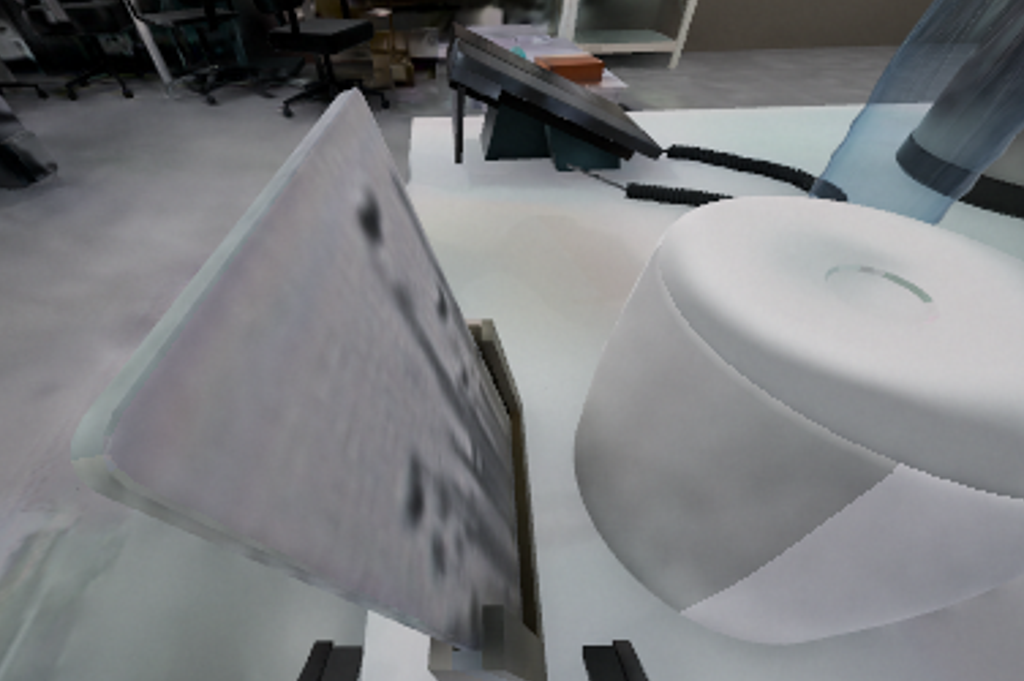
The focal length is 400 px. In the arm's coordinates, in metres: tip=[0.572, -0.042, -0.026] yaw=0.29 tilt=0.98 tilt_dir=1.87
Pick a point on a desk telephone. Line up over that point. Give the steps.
Desk telephone: pixel (505, 121)
Where the gripper would land: (472, 669)
Error right in the picture ≈ 0.030 m
Error up in the picture ≈ 0.375 m
Picture right, in the arm's axes = (cos(yaw), sin(yaw)) = (cos(0.29), sin(0.29)) = (0.958, 0.286)
Picture up, in the arm's axes = (-sin(yaw), cos(yaw)) = (-0.286, 0.958)
Move = error right * picture right + error up * picture up = 0.030 * (0.958, 0.286) + 0.375 * (-0.286, 0.958) = (-0.079, 0.368) m
New position = tip + move = (0.572, -0.042) + (-0.079, 0.368) = (0.493, 0.326) m
Length of the move = sqrt((-0.079)^2 + 0.368^2) = 0.376 m
Already lined up (within 0.02 m)? 0.376 >= 0.02, so no
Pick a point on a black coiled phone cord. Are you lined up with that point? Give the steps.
Black coiled phone cord: pixel (766, 167)
Where the gripper would land: (472, 669)
Error right in the picture ≈ 0.259 m
Error up in the picture ≈ 0.335 m
Picture right, in the arm's axes = (cos(yaw), sin(yaw)) = (cos(0.29), sin(0.29)) = (0.958, 0.286)
Picture up, in the arm's axes = (-sin(yaw), cos(yaw)) = (-0.286, 0.958)
Move = error right * picture right + error up * picture up = 0.259 * (0.958, 0.286) + 0.335 * (-0.286, 0.958) = (0.152, 0.395) m
New position = tip + move = (0.572, -0.042) + (0.152, 0.395) = (0.724, 0.353) m
Length of the move = sqrt(0.152^2 + 0.395^2) = 0.423 m
Lined up (within 0.02 m)? 0.423 >= 0.02, so no
